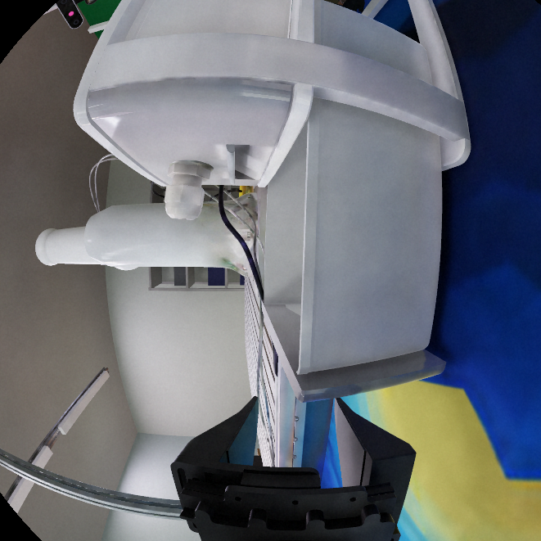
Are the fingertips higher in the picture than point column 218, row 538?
Yes.
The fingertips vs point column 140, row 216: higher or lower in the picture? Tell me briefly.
The fingertips are lower in the picture.
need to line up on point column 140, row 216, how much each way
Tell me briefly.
It needs 29.6 centimetres to the left and 22.2 centimetres up.
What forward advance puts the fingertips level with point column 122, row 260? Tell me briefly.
I'd say 24.8 centimetres.
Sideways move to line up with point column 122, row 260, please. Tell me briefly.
Around 34.6 centimetres to the left.
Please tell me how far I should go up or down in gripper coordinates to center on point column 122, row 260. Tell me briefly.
Move the gripper 14.2 centimetres up.
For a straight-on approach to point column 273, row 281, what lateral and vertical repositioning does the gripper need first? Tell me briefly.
Just 2.3 centimetres to the left and 9.0 centimetres up.
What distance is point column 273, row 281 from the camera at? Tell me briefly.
The depth is 24.9 centimetres.
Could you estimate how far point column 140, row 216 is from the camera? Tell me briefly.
Looks like 40.4 centimetres.
